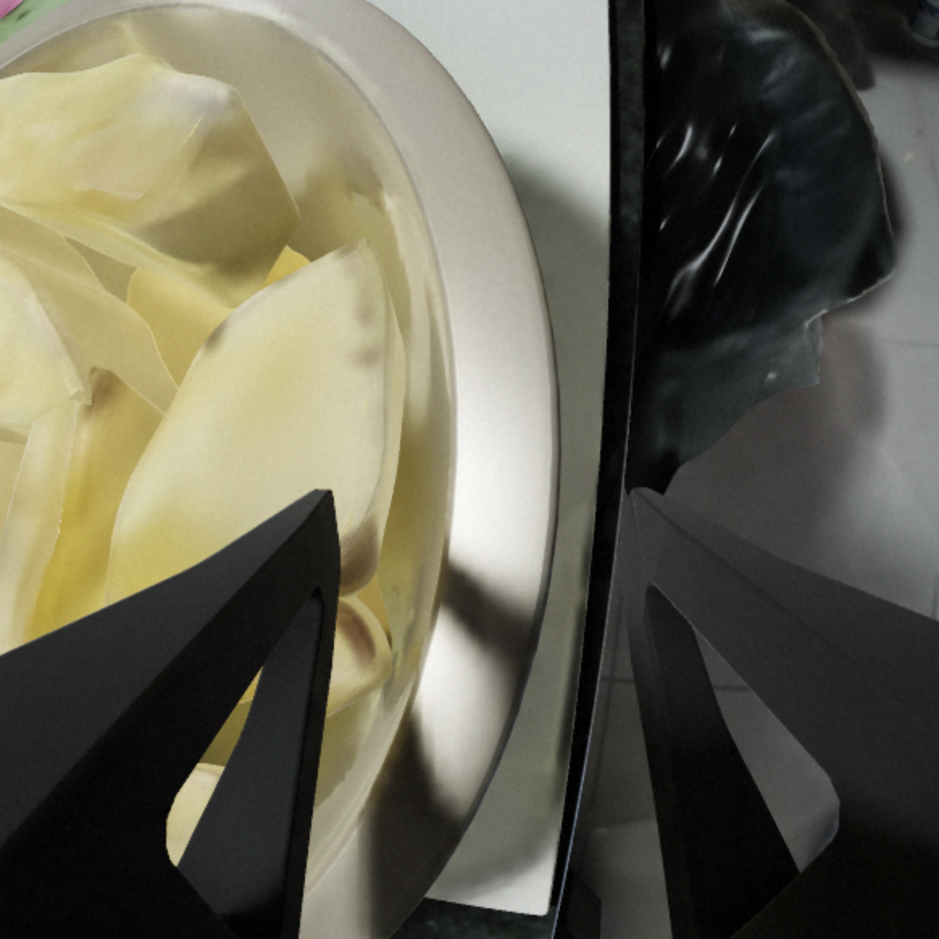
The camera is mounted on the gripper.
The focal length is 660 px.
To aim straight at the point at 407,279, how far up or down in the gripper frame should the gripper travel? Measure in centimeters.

1.2 centimeters up

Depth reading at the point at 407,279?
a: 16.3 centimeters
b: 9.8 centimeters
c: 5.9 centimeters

a

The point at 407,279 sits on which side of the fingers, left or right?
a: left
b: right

a

